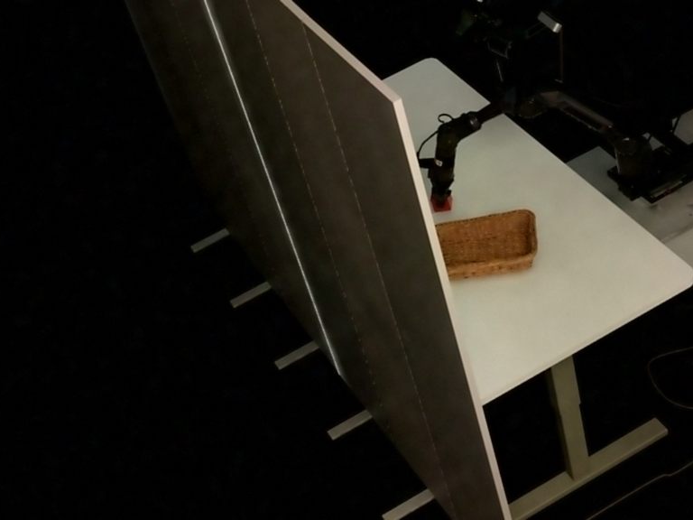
Operator: what is distance of the brown wicker basket near [522, 258] to the camera
A) 2.14 m
B) 1.31 m
C) 3.49 m
Robot: C) 3.49 m
Operator: In the actual world, point [620, 399] is how far from the brown wicker basket near [522, 258]?
A) 1.33 m
B) 0.86 m
C) 0.56 m
Robot: B) 0.86 m
Operator: I want the one farther from the camera, point [496, 86] or point [131, 309].
A) point [131, 309]
B) point [496, 86]
Robot: A) point [131, 309]
Operator: Point [525, 120]: more than 2 m from the lens or not?
A) No
B) Yes
Robot: B) Yes
Operator: Need to know the nearer one: point [381, 347] or point [95, 445].
A) point [95, 445]
B) point [381, 347]
Robot: B) point [381, 347]
Operator: How far is point [620, 399] from where the picture was taken?
A) 2.21 m
B) 4.12 m
C) 7.67 m
Robot: B) 4.12 m
Operator: Give me the depth of point [667, 194].
A) 14.81 m
B) 4.05 m
C) 7.74 m
D) 28.32 m
Robot: B) 4.05 m
